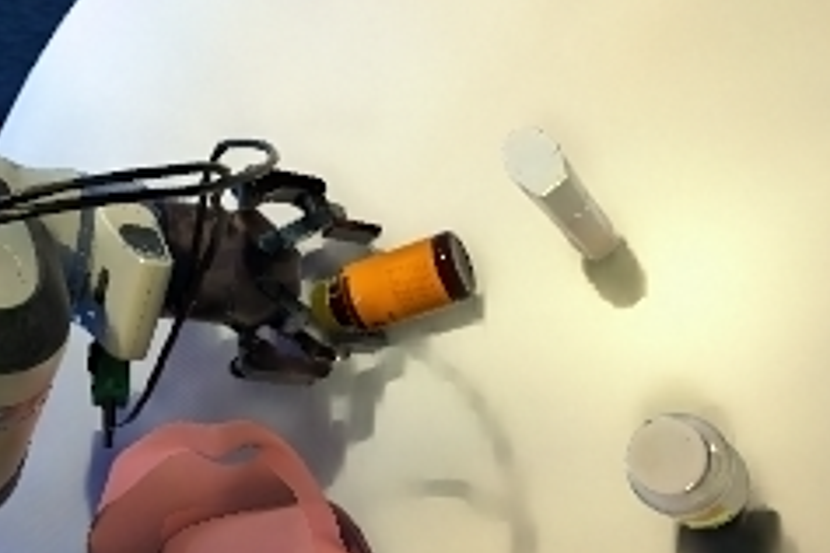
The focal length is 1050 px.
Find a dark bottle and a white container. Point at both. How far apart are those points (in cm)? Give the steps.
Dark bottle: at (404, 292), depth ≈ 69.1 cm
White container: at (590, 229), depth ≈ 63.7 cm
Gap across the image ≈ 11.5 cm
Depth gap = 69.1 - 63.7 = 5.4 cm
Total distance = √(gap across the image² + depth gap²) = √(11.5² + 5.4²) = 12.7 cm
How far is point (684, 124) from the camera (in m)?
0.679
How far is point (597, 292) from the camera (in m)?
0.675
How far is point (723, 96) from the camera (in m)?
0.672
